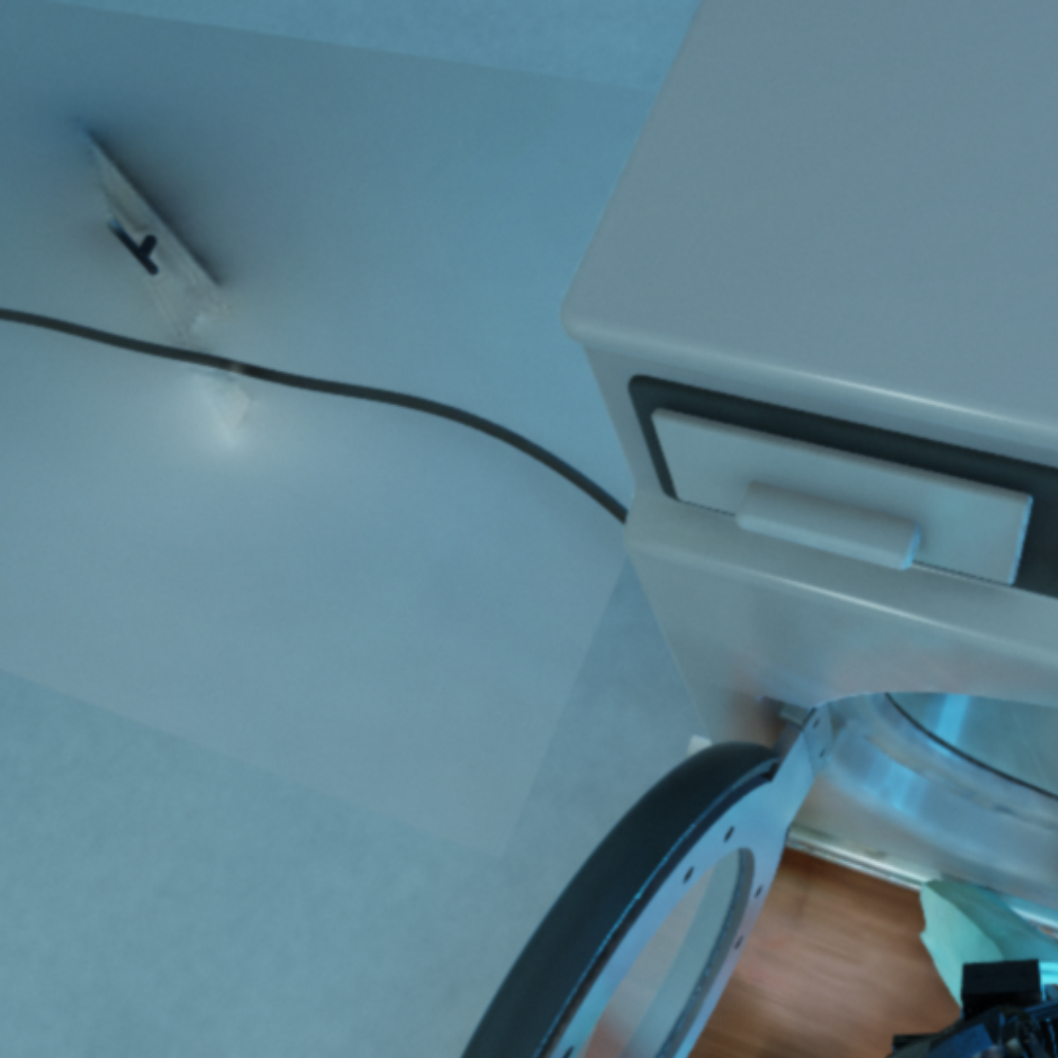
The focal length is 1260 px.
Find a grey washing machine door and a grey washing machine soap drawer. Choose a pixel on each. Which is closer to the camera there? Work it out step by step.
Grey washing machine door: at (693, 918), depth ≈ 51.9 cm
Grey washing machine soap drawer: at (786, 471), depth ≈ 34.2 cm
Compare the depths: 34.2 < 51.9
Answer: grey washing machine soap drawer
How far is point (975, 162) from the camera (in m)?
0.322
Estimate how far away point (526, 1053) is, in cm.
39.2
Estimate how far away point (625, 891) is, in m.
0.411
